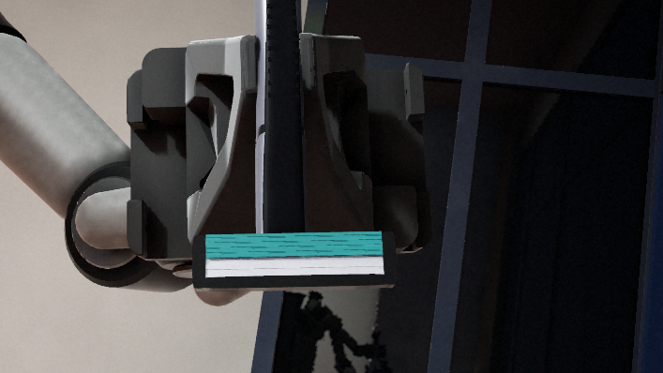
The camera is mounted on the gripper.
Can you see whether the razor cartridge at x=268, y=266 or the surface at x=339, y=229 is farther from the camera?
Answer: The surface at x=339, y=229
What depth would a depth sensor at the camera report for the surface at x=153, y=99?
Answer: 0.252 m
Tell me how far into the scene the surface at x=384, y=258 sits, measured from the camera.
Answer: 0.155 m
Report the point-to-point distance between the razor cartridge at x=268, y=266 and the surface at x=153, y=99.
Answer: 0.117 m
What's the z-distance of the surface at x=401, y=246 from the camera?
Answer: 0.248 m
I'd like the distance from the camera to the surface at x=331, y=202.
Answer: 0.219 m
Depth reading at the surface at x=33, y=51?
Answer: 0.451 m
How long would a straight line from the surface at x=33, y=51 to the surface at x=31, y=180 be?
Answer: 0.085 m
